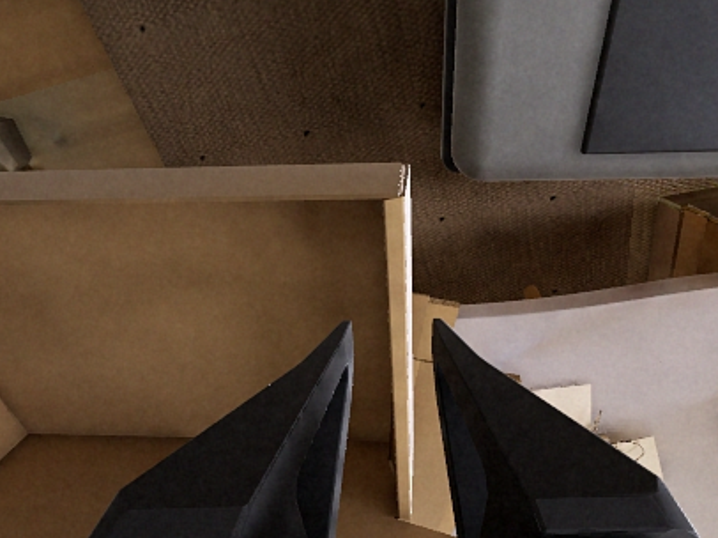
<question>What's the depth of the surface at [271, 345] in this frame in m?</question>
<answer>0.220</answer>
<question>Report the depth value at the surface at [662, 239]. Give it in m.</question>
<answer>0.548</answer>
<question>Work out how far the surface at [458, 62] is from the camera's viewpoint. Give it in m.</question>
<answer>0.353</answer>
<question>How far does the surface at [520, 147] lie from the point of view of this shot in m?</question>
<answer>0.358</answer>
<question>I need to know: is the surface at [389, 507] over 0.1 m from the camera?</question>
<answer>Yes.</answer>
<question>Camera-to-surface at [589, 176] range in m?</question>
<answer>0.373</answer>
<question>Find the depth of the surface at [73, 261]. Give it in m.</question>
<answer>0.208</answer>
